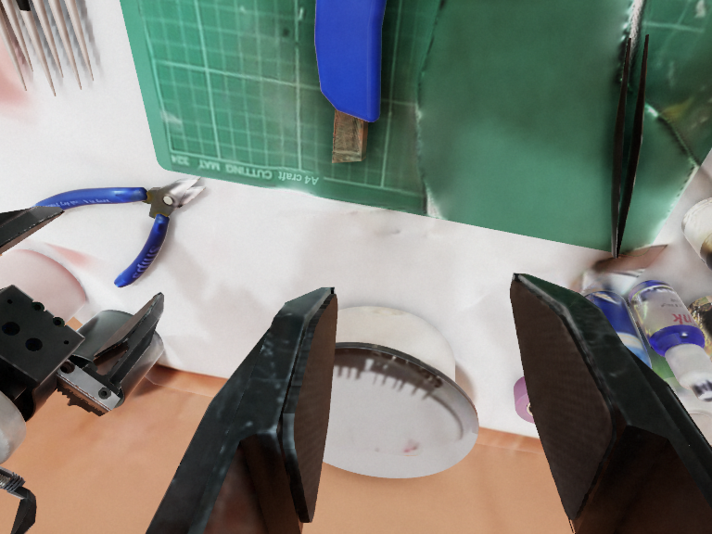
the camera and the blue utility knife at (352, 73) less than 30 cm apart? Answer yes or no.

yes

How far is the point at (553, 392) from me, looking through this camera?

7.1 cm

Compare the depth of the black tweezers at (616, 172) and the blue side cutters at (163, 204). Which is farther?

the blue side cutters

